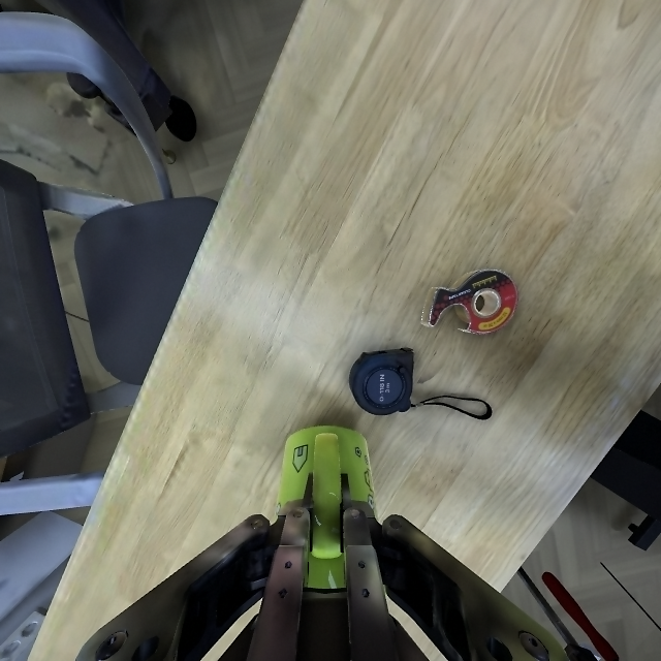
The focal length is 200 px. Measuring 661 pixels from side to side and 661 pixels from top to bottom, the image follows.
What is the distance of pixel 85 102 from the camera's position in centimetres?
79.4

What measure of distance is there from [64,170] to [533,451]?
1.673 metres

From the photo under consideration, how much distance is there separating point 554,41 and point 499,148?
0.317 feet

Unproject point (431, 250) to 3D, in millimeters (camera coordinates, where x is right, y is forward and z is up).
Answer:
(104, 204, 82)

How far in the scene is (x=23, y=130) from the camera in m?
0.807

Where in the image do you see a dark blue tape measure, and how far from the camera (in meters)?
(383, 370), 0.186 meters

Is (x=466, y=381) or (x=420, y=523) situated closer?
(x=466, y=381)

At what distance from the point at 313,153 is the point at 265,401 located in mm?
261

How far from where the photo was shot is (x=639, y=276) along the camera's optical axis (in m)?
0.207

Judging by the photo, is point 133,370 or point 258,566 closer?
point 258,566

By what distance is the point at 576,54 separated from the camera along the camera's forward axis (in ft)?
0.598

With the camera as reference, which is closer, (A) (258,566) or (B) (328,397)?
(A) (258,566)

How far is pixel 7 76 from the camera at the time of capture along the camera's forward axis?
2.573ft

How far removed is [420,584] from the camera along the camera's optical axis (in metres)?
0.085

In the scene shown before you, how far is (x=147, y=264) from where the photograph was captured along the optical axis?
0.442 meters

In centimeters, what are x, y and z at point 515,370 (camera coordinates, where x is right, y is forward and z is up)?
(20.5, 22.0, -4.4)

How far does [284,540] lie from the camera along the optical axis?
8.6 centimetres

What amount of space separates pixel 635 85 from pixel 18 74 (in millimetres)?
1807
